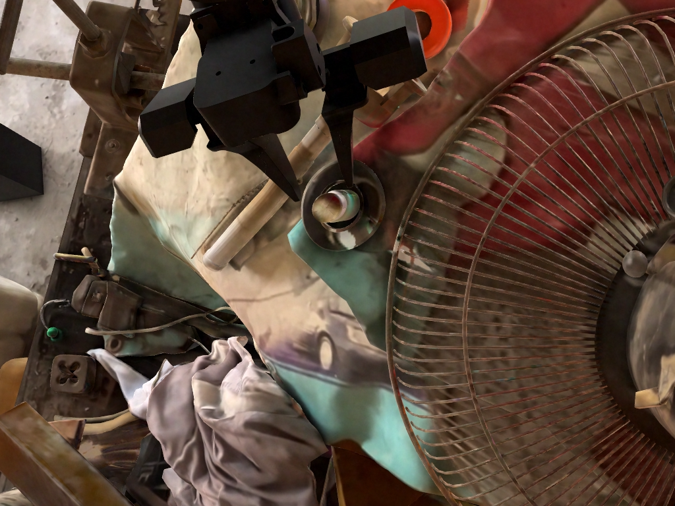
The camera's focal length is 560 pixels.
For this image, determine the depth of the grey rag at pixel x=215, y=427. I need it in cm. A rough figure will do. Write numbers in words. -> Fifty-one centimetres
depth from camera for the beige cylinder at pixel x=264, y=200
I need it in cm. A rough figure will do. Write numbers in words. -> Forty-seven centimetres
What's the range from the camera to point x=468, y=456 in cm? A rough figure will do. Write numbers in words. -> Forty-six centimetres
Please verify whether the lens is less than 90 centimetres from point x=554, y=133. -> Yes
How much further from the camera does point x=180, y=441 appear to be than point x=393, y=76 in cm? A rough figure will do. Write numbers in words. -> Twenty-two centimetres
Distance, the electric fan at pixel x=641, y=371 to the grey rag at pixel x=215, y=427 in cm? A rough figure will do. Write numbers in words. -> Thirty-six centimetres
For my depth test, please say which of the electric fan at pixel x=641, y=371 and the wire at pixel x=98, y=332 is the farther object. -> The wire
